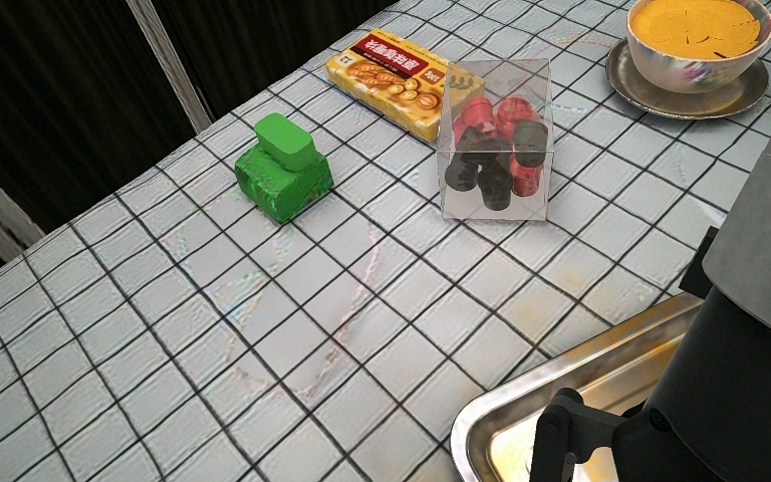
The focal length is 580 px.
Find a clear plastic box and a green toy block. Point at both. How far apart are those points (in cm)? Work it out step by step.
Clear plastic box: pixel (488, 113), depth: about 44.1 cm
Green toy block: pixel (285, 186), depth: about 48.4 cm
Difference across the image: about 17.0 cm
Depth difference = 48.4 - 44.1 = 4.3 cm
Distance = sqrt(difference across the image^2 + depth difference^2) = sqrt(17.0^2 + 4.3^2) = 17.5 cm
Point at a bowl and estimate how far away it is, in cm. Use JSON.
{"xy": [716, 74], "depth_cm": 48.2}
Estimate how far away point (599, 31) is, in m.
0.611
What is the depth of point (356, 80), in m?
0.578
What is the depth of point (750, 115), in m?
0.507
